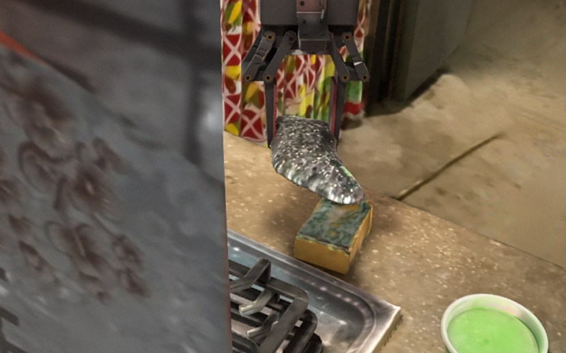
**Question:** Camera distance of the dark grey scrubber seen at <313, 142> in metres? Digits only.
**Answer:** 0.77

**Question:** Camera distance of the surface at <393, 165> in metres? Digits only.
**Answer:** 2.60

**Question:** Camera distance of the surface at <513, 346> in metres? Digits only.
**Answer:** 0.85

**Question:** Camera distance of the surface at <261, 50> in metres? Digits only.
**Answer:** 0.74

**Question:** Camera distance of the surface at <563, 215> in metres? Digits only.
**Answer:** 2.42

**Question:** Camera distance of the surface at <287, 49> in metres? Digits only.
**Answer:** 0.74

